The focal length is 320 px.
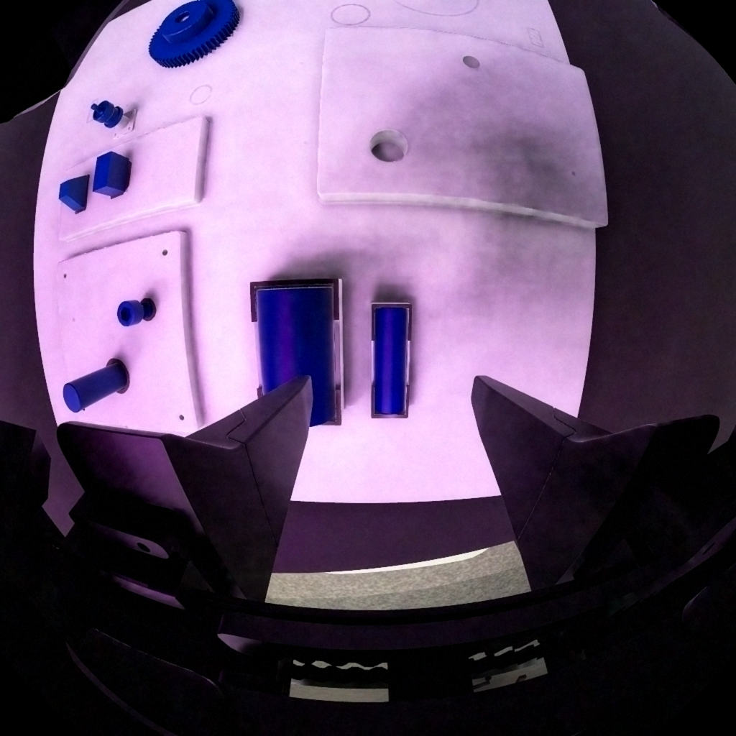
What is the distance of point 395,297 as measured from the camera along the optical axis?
15.0cm

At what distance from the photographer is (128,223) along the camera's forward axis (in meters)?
0.136

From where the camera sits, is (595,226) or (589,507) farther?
(595,226)

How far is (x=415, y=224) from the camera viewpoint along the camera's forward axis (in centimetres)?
14.1

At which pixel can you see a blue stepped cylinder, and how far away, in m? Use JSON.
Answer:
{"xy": [115, 114], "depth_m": 0.102}

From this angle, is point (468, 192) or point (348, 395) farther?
point (348, 395)

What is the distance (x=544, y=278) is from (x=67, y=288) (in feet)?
0.939

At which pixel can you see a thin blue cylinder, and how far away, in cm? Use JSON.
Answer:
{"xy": [385, 350], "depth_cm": 14.2}

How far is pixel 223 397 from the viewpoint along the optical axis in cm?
16.3

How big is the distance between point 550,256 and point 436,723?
18.2 cm

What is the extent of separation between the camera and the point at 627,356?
0.164 meters

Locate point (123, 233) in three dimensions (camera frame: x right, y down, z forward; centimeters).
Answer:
(-14.3, -7.9, 13.8)

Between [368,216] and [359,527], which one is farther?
[359,527]

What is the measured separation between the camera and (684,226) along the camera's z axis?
138 millimetres

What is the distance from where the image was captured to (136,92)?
0.366 feet

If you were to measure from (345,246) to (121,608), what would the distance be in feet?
0.499

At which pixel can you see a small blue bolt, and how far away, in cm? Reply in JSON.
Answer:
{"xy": [134, 310], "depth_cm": 12.4}

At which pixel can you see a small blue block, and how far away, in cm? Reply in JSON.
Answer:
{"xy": [77, 192], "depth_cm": 11.4}

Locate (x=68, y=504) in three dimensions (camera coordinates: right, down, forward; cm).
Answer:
(-30.3, 13.8, 20.1)

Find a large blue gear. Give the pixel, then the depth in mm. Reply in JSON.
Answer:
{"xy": [207, 45], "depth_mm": 101}

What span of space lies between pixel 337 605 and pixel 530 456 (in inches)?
67.93

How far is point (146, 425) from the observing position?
159mm
